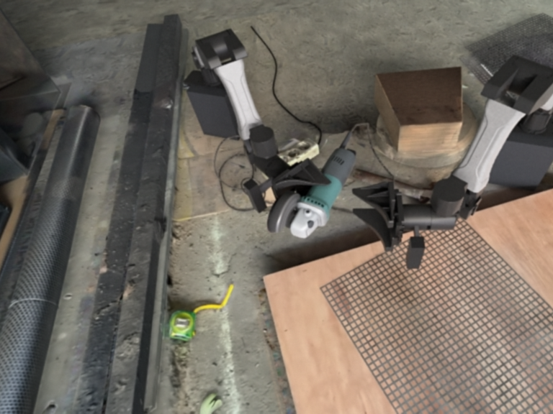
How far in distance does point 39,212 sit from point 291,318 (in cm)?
78.4

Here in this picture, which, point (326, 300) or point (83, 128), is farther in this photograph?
point (83, 128)

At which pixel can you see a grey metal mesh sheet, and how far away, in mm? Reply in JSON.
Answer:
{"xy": [456, 405], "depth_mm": 731}

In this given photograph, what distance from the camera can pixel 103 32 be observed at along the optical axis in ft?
6.349

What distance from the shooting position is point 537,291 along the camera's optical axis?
83.3 cm

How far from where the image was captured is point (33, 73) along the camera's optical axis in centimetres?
158.7

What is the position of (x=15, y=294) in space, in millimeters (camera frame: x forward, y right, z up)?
(984, -628, -212)

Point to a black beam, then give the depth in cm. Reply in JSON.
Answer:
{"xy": [147, 256], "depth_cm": 101.5}

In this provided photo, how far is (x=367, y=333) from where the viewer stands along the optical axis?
0.842 m

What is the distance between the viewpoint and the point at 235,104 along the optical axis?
3.017ft

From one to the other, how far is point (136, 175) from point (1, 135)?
1.531 ft

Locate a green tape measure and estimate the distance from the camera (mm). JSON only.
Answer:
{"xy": [186, 325], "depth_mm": 949}

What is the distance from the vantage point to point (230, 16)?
1.901 meters

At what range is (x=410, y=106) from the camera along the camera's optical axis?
110.5cm

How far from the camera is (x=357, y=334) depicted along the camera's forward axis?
33.27 inches

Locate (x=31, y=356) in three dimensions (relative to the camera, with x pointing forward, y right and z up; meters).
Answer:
(0.901, -0.541, -0.333)

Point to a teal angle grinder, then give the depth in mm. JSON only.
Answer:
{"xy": [340, 169], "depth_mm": 859}

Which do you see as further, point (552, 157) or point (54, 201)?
point (54, 201)

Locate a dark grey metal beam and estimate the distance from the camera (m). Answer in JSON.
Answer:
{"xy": [176, 141], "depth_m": 1.356}

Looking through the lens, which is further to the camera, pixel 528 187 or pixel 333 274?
pixel 528 187

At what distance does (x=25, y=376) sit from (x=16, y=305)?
0.573 ft

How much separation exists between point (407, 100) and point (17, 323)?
3.813ft

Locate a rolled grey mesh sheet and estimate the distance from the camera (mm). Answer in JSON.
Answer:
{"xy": [50, 263], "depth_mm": 1043}
